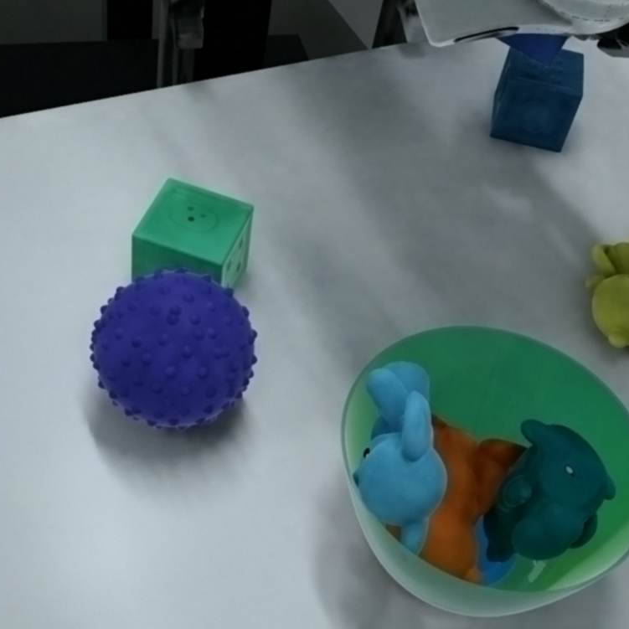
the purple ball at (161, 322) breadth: 3.3 inches
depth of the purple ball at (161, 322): 21.0 inches
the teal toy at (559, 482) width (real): 2.0 inches
